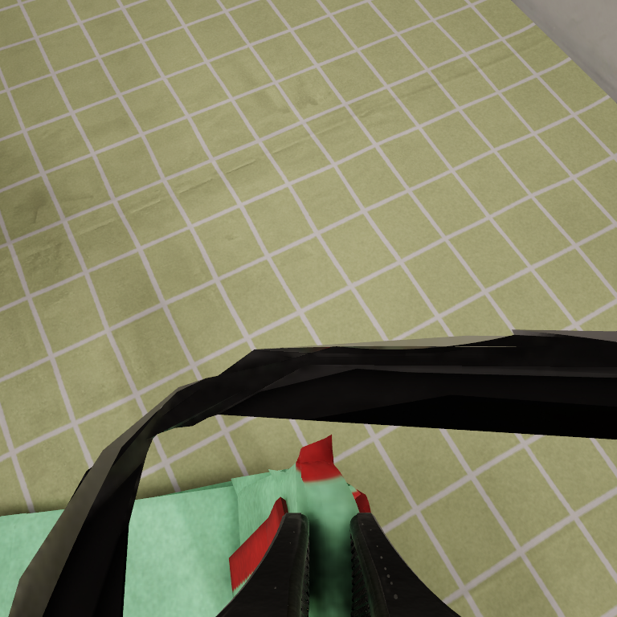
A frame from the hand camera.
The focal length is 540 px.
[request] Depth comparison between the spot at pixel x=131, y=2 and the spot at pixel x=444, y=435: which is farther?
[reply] the spot at pixel x=131, y=2
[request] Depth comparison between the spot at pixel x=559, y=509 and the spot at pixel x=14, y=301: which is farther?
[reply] the spot at pixel x=14, y=301
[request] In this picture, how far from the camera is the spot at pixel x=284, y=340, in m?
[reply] around 0.351 m
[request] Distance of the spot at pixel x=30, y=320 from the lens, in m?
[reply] around 0.355 m
